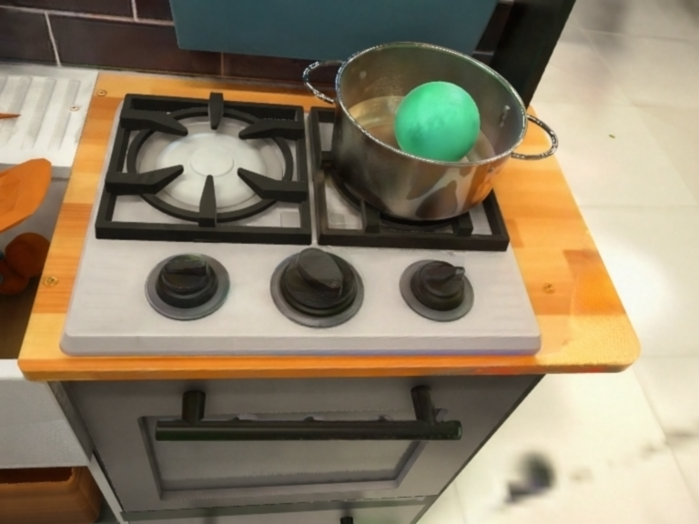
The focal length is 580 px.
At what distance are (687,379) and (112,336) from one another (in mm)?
1108

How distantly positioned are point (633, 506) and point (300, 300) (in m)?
0.839

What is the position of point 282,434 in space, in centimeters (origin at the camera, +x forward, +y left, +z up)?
(38.7, 4.4, -11.4)

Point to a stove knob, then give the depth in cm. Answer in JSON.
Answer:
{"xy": [433, 279], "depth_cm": 37.1}

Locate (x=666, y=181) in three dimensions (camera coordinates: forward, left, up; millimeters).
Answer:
(1482, -804, 204)

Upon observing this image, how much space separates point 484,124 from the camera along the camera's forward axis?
43.6 centimetres

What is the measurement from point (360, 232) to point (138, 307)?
148 millimetres

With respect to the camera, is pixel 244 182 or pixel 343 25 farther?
pixel 343 25

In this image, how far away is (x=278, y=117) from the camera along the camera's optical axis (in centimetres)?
47.0

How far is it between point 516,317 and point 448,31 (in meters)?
0.230

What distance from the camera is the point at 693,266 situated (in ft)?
4.274

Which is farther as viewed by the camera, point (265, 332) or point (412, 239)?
point (412, 239)

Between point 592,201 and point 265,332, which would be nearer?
point 265,332

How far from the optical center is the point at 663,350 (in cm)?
113.9

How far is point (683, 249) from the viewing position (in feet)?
4.367

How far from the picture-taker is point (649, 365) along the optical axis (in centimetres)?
111.2

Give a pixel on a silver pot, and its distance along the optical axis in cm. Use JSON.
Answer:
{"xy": [373, 133], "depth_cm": 44.5}

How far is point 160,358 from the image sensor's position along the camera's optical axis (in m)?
0.343

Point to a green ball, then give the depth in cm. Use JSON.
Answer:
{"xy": [440, 120], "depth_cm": 38.6}

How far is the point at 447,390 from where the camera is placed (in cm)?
43.7
